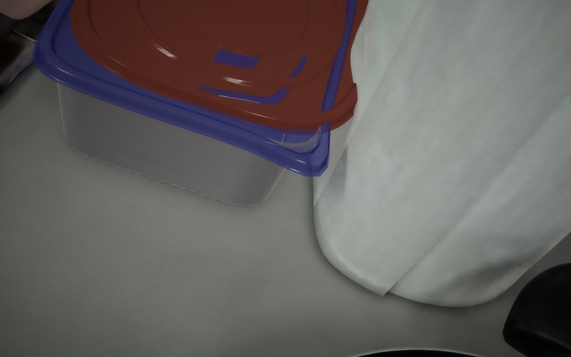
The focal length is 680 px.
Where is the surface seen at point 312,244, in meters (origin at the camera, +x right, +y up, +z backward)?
(0.017, -0.041, -0.419)

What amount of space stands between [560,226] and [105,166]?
259 millimetres

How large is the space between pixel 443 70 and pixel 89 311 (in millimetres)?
218

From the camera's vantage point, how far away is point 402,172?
1.075ft

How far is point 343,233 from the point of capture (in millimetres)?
388

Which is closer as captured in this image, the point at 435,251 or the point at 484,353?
the point at 435,251

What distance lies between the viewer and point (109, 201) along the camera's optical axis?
15.70 inches

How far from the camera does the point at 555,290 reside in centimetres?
30.7

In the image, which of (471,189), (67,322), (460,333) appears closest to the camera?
(471,189)

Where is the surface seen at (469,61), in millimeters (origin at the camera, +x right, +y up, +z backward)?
(74, 46, -270)

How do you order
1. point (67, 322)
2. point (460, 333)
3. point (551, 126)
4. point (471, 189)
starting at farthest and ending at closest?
point (460, 333) > point (67, 322) > point (471, 189) > point (551, 126)

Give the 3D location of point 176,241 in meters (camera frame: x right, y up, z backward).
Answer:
(-0.064, -0.037, -0.395)

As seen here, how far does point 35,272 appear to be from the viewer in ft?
1.190

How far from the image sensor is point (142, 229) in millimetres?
394

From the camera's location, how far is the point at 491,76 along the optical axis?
0.875 ft

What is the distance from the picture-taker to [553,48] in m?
0.245

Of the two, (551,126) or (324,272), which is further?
(324,272)

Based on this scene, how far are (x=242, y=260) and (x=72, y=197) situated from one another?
0.348 ft

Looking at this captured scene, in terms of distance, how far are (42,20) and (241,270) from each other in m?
0.218

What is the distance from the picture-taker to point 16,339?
34.1 centimetres

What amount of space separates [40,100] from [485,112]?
0.919ft

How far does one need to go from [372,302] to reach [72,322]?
172mm

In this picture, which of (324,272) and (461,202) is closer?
(461,202)
